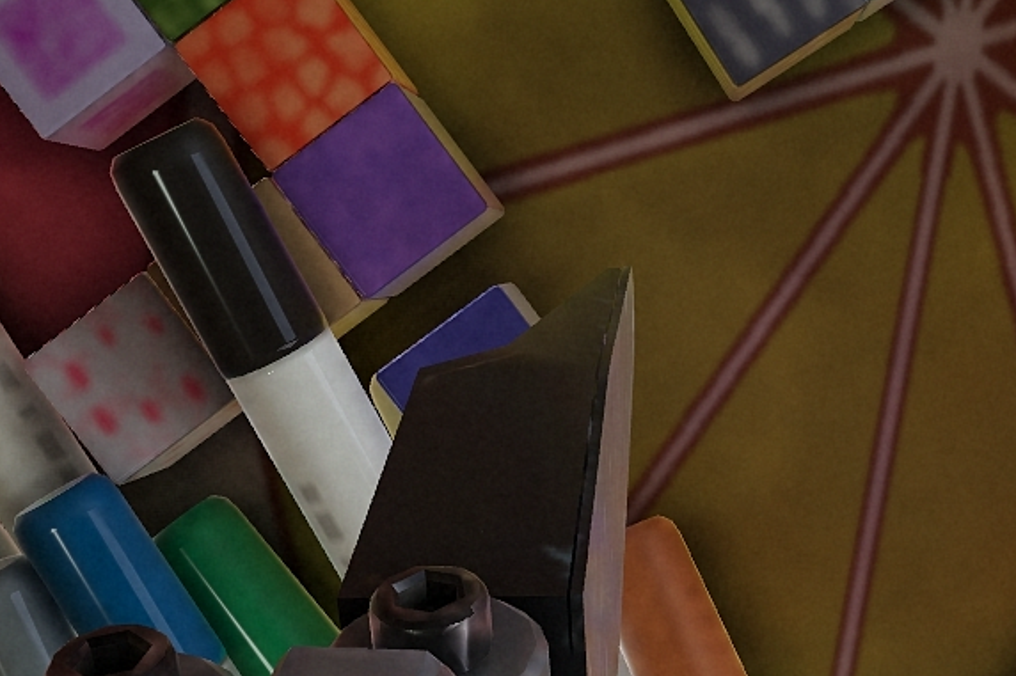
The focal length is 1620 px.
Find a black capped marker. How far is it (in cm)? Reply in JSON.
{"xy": [325, 410], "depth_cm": 19.6}
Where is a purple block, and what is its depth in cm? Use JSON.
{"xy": [366, 167], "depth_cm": 20.4}
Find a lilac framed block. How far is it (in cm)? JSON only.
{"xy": [36, 52], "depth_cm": 20.2}
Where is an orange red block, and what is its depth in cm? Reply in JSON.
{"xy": [253, 71], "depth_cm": 20.3}
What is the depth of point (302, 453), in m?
0.20
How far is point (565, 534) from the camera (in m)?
0.08
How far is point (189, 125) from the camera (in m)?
0.19
